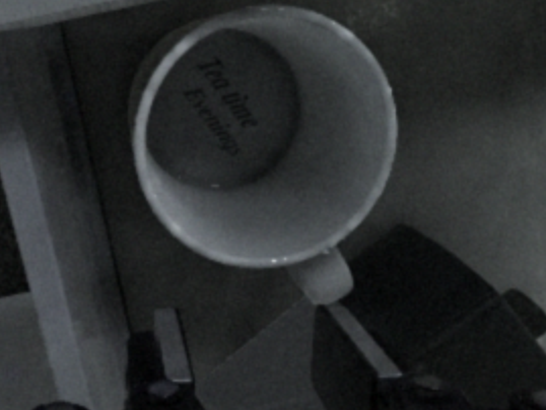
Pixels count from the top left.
Looking at the surface at x=128, y=230 and the surface at x=35, y=226, the one further back is the surface at x=128, y=230.
The distance from the camera to the mug at x=273, y=124 is 325mm.
The front-to-back separation from the surface at x=171, y=53 back to the surface at x=262, y=167 is 114mm.
The camera sees the surface at x=118, y=189 at a depth of 323mm.
The real-world distance between the surface at x=390, y=106 and the mug at x=273, y=124 is approximately 96mm.
Looking at the surface at x=130, y=19 and the surface at x=390, y=106, what sits nearer the lens is the surface at x=390, y=106.
The surface at x=262, y=167 and the surface at x=118, y=189 sit about 70mm from each other.
